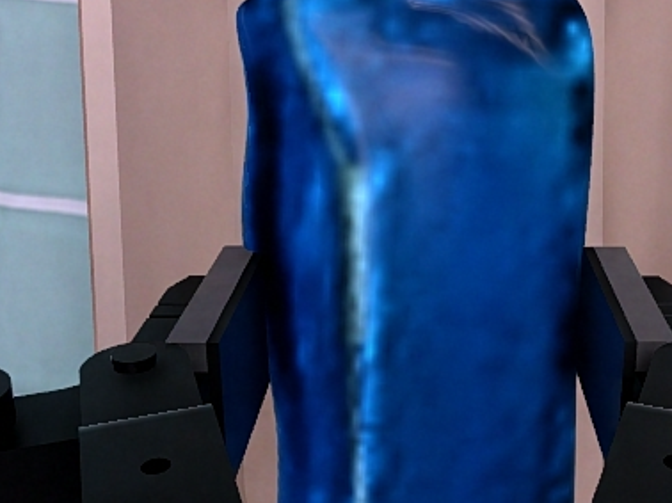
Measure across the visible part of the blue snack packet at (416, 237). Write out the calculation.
Real size ≈ 5.3 cm
Edges: (242, 237), (584, 237)
Size in pixels = 584 − 242 = 342 px
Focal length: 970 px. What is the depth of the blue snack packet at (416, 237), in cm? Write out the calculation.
Distance = focal length × real size ÷ size in pixels = 970 × 5.3 ÷ 342 = 15.0 cm
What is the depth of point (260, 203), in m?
0.146
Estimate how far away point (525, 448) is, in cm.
15.6
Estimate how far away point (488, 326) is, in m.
0.149
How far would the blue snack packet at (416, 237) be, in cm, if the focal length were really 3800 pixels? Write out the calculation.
Distance = focal length × real size ÷ size in pixels = 3800 × 5.3 ÷ 342 = 58.9 cm
